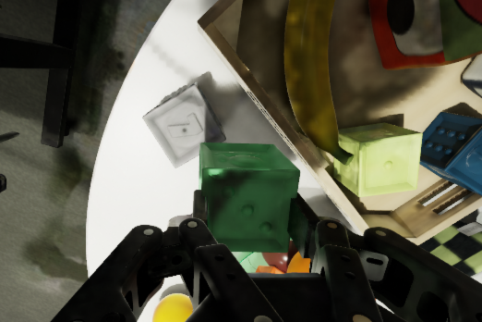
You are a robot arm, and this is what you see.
**How far forward, along the gripper's axis, is the dark blue cube at pixel (477, 140) from the tips of the jaws?**
roughly 78 mm

**Lateral offset direction of the dark blue cube at pixel (477, 140) relative to the TCP: left or right?**
right

**What's the approach-axis offset to the light green cube at pixel (374, 156) from the fingertips?**
roughly 81 mm

**Which of the gray cube at pixel (178, 143) and the yellow banana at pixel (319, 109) is closer to the fingertips?**
the gray cube

